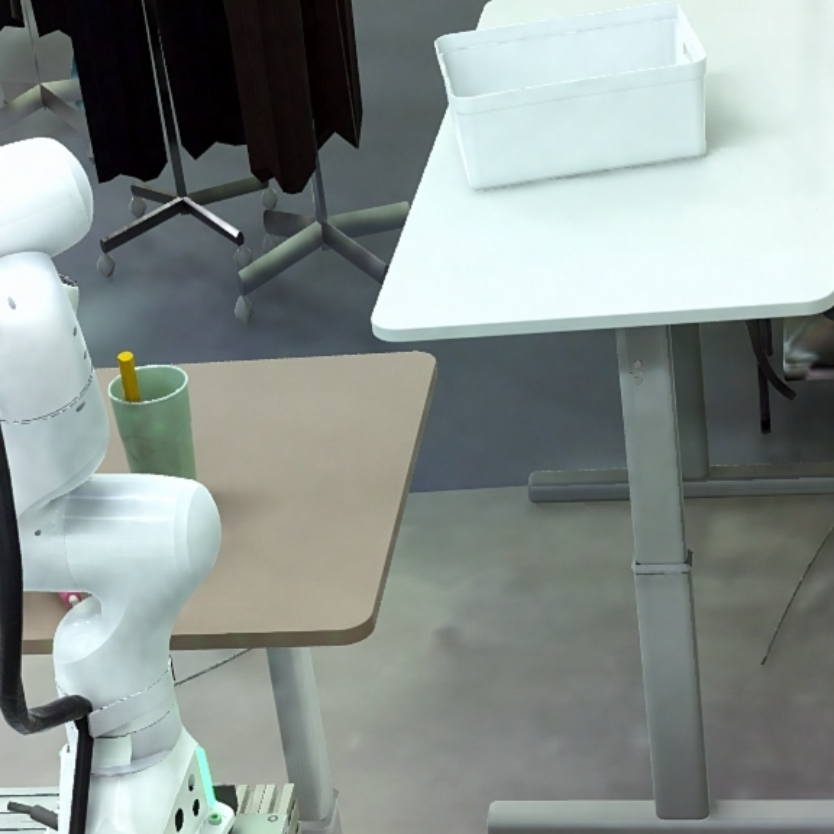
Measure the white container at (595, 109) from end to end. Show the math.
Physical span ≈ 34.6 cm
Opposite edges: (450, 114), (705, 75)
Apparent span = sqrt((705 - 450)^2 + (114 - 75)^2) = 258 px
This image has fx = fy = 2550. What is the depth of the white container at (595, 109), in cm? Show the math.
Distance from the camera = focal length * physical span / apparent span = 2550 * 34.6 / 258 = 342.0 cm
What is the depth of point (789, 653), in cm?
399.0
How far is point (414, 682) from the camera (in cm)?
407.2
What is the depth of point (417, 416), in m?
2.98
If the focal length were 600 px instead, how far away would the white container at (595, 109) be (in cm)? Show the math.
Distance from the camera = focal length * physical span / apparent span = 600 * 34.6 / 258 = 80.5 cm
